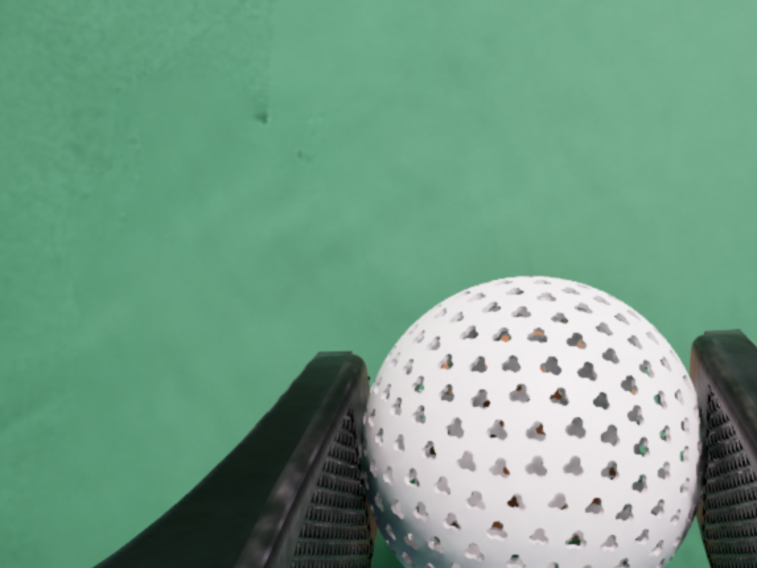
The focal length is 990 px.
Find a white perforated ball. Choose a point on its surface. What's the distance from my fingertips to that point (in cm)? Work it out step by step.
Where the fingertips would meet: pixel (529, 402), depth ≈ 12.4 cm
White perforated ball: pixel (393, 423), depth ≈ 10.4 cm
Ahead = object depth - fingertip depth = 10.4 - 12.4 = -2.0 cm
Right of the fingertips ≈ -1.6 cm
Down from the fingertips ≈ 0.0 cm
Distance = sqrt(ahead^2 + right^2 + down^2) = sqrt((-2.0)^2 + (-1.6)^2 + 0.0^2) = 2.6 cm
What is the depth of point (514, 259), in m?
0.197
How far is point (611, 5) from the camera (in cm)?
19.8
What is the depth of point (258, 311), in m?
0.200
